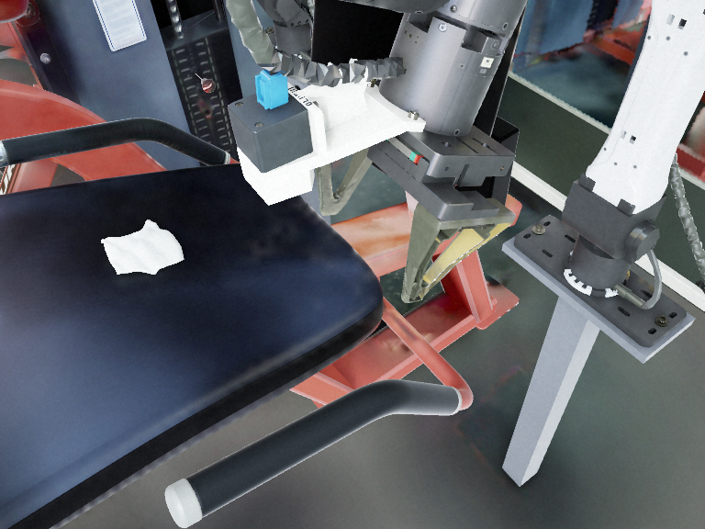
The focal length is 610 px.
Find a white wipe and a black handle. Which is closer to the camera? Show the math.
White wipe: pixel (142, 253), depth ≈ 71.5 cm
Black handle: pixel (110, 133), depth ≈ 89.6 cm
Comparison: 71.5 < 89.6
Closer to the camera: white wipe
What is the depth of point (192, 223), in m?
0.795
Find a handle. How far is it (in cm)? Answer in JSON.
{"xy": [227, 485], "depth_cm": 50.5}
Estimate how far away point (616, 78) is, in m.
1.254
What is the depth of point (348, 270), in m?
0.776
